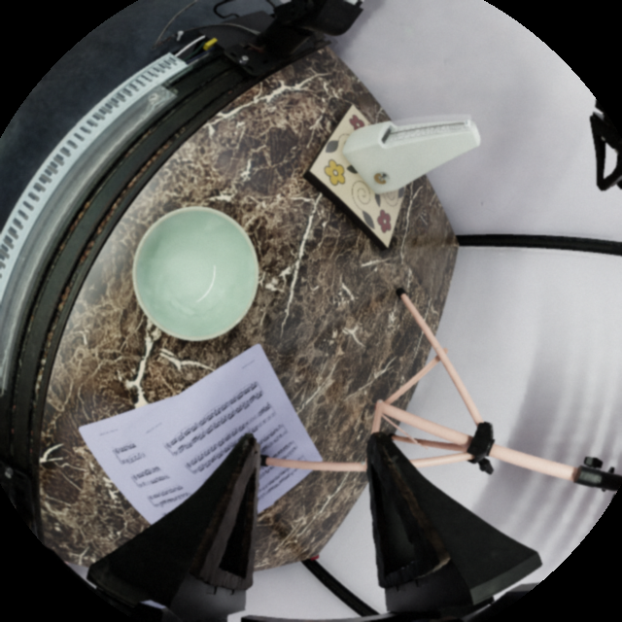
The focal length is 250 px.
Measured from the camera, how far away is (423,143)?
255 mm

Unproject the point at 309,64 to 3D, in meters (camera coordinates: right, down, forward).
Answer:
(-0.003, -0.441, 0.280)

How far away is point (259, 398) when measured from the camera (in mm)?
312

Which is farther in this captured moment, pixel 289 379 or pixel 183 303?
pixel 289 379

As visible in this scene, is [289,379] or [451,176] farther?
[451,176]

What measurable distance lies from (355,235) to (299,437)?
34.6 cm

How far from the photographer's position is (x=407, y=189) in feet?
1.566

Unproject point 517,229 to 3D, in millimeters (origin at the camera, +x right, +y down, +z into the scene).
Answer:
(644, -253, 543)

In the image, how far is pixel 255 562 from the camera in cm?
33.8

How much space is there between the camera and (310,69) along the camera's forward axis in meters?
0.284

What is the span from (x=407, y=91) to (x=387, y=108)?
0.249 ft

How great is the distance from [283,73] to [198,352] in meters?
0.433

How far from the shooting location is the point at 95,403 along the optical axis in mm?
182

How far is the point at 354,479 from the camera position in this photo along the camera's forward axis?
49.5cm

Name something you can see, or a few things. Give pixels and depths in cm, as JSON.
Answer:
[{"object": "pink music stand", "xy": [482, 435], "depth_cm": 24.9}, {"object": "white metronome", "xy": [363, 156], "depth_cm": 31.7}, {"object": "light green bowl", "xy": [190, 285], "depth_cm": 23.5}, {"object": "floral tile", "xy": [352, 192], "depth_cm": 34.9}]

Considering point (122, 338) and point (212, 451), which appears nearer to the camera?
point (122, 338)

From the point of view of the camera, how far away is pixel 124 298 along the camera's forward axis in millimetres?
200

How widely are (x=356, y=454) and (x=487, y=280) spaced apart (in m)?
0.627
